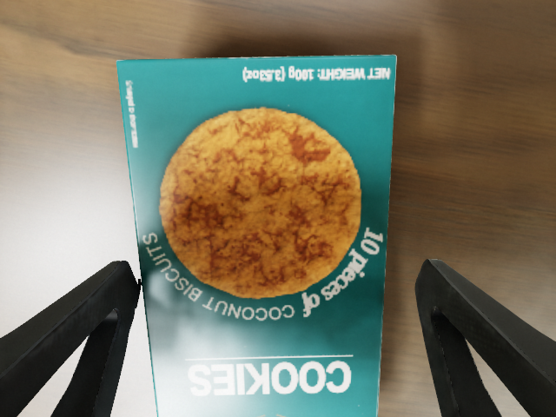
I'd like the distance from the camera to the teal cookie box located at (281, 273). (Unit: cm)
The teal cookie box located at (281, 273) sits about 10.2 cm away.
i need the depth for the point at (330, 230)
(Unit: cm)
Around 9.9 cm.
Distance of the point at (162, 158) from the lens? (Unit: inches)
The camera is 3.7 in from the point at (162, 158).
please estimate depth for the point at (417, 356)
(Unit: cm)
The depth is 15.8 cm.
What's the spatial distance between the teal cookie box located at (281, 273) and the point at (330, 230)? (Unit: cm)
About 2.0 cm apart.
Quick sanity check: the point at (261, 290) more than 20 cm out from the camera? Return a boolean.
false
